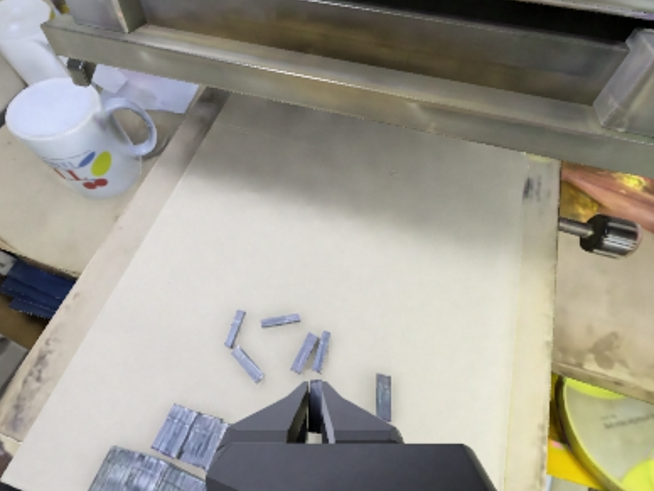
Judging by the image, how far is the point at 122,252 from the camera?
9.39 inches

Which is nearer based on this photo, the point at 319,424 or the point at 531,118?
the point at 531,118

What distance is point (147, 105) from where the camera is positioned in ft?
1.50

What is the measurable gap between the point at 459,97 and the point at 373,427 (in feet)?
0.37

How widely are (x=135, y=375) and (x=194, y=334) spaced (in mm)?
40

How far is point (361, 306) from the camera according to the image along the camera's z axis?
0.714 feet

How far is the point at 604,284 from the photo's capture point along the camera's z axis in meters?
0.36

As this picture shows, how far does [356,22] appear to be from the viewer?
0.397 ft

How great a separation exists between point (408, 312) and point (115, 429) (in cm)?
18.4

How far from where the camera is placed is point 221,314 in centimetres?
21.4

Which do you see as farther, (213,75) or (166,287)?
(166,287)

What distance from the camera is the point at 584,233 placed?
27.9 cm

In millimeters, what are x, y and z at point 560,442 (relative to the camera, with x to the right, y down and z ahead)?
(246, 208, 356)

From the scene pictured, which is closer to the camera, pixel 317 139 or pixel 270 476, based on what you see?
pixel 270 476

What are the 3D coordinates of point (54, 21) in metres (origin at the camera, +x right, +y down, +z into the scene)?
(-0.114, -0.093, 0.140)

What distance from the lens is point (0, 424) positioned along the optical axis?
189mm

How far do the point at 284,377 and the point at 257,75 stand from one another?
15.9cm
